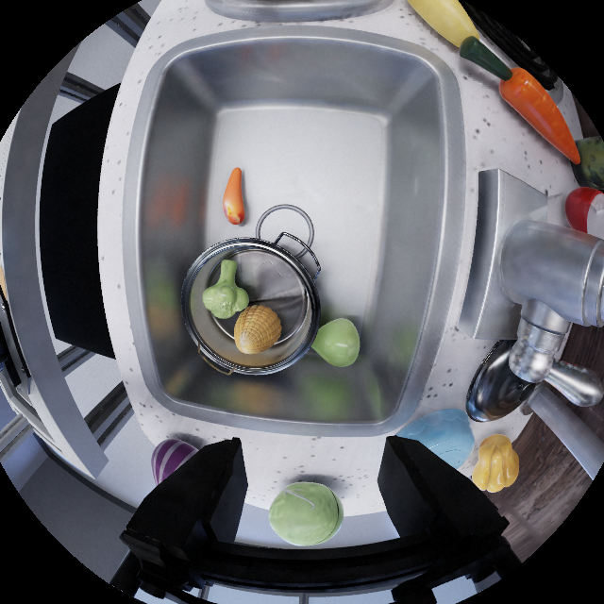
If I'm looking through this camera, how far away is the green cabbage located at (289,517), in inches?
4.7
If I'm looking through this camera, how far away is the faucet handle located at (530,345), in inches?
2.8
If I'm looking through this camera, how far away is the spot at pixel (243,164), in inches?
6.1
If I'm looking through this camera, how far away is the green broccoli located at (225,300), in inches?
5.9
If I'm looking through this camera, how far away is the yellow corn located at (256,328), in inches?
6.2
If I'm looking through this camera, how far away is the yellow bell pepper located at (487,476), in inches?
4.9
